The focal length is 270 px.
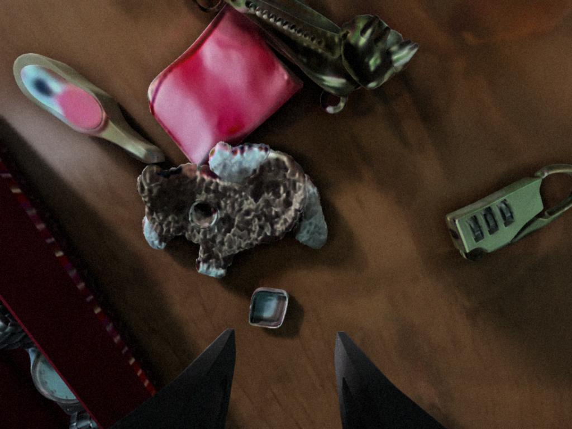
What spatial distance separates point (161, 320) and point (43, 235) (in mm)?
62

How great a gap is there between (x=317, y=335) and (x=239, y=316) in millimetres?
40

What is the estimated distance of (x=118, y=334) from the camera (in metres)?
0.127

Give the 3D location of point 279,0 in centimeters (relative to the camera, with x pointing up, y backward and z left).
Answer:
(6.3, -7.9, 0.2)

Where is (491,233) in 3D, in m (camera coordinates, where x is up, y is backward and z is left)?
(-0.008, -0.108, -0.083)

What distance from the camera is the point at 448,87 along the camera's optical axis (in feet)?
0.343

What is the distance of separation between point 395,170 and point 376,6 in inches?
2.40

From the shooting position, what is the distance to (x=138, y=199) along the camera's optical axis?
0.118m

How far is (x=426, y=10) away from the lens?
9.8 centimetres

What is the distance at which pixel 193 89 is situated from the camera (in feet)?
0.328

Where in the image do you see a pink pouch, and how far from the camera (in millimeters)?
(225, 67), 94 millimeters

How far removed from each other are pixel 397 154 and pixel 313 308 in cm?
8.0

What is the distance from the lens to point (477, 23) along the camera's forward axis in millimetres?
99

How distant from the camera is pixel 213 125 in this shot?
0.102m

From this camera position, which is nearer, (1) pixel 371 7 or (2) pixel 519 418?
(1) pixel 371 7

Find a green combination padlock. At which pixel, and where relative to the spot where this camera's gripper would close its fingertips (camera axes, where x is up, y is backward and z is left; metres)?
[476, 229], offset (0.043, -0.003, -0.075)

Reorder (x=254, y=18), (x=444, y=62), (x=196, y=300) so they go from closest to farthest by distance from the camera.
1. (x=254, y=18)
2. (x=444, y=62)
3. (x=196, y=300)

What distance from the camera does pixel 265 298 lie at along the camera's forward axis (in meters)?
0.127
